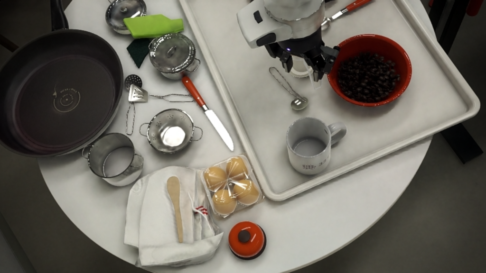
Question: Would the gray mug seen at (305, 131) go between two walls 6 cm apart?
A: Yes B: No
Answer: B

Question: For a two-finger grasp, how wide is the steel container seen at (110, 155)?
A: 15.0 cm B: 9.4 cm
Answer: B

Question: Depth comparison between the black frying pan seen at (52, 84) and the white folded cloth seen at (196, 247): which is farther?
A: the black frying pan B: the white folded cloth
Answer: A

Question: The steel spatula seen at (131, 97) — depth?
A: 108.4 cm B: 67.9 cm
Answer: A

